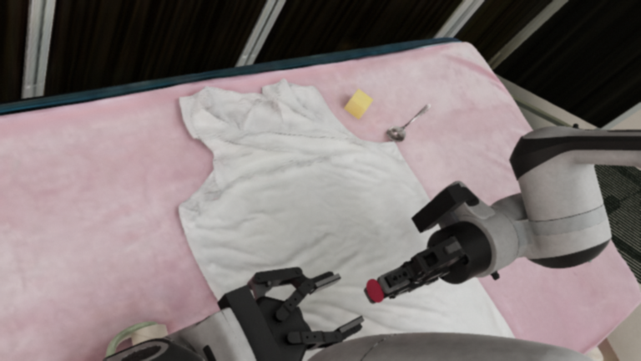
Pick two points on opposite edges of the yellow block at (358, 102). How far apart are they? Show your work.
True span: about 4.5 cm
Edge pixels: (351, 113), (365, 94)
Apparent span = sqrt((365 - 351)^2 + (113 - 94)^2) = 24 px
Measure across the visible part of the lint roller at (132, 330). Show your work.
True span: about 6.0 cm
Edge pixels: (106, 349), (148, 320)
Apparent span = sqrt((148 - 106)^2 + (349 - 320)^2) = 51 px
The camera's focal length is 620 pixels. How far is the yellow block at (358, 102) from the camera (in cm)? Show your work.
Depth = focal length * true span / apparent span = 620 * 4.5 / 24 = 116.2 cm
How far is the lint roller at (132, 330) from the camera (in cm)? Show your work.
Depth = focal length * true span / apparent span = 620 * 6.0 / 51 = 72.9 cm
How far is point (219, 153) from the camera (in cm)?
99.8
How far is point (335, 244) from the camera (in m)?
1.004
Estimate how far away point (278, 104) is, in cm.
108.1
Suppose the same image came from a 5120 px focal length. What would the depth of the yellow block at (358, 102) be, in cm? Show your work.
Depth = focal length * true span / apparent span = 5120 * 4.5 / 24 = 960.0 cm
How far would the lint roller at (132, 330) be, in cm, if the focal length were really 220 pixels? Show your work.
Depth = focal length * true span / apparent span = 220 * 6.0 / 51 = 25.9 cm
